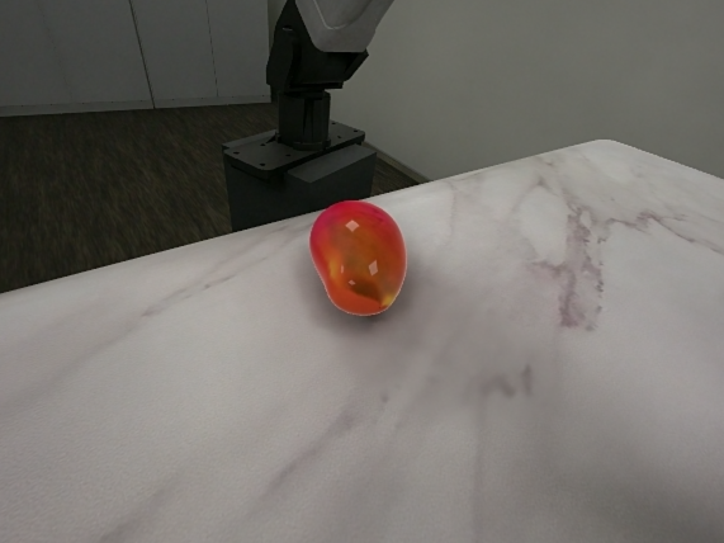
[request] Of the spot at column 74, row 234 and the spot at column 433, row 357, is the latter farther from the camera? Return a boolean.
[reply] False
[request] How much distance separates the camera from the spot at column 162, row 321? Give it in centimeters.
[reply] 21.5
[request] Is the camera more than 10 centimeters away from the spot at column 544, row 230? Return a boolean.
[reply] True
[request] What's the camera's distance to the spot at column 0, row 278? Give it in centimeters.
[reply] 118.3
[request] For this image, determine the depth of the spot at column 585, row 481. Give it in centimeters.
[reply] 17.1
